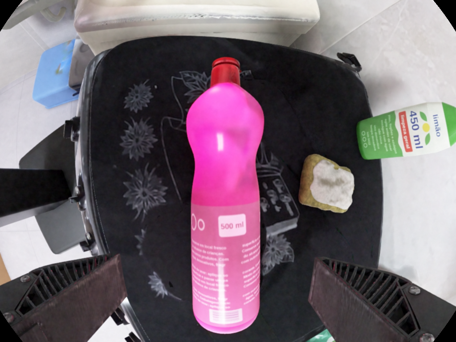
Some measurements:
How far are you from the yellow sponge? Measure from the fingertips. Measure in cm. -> 15.8
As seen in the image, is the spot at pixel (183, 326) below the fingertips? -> yes
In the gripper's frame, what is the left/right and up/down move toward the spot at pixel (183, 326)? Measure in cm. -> left: 5.8, down: 14.6
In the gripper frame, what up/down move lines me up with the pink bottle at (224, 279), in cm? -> down: 3.1
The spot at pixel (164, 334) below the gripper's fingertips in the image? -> yes
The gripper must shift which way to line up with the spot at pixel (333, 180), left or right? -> right
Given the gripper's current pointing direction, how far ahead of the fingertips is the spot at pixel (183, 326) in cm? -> 8.8
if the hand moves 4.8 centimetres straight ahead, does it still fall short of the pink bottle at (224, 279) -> no
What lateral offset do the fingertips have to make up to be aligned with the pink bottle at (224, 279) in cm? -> left: 0.2
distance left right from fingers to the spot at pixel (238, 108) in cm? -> right: 0.8
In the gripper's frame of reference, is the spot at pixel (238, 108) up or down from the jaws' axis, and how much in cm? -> up: 10.1
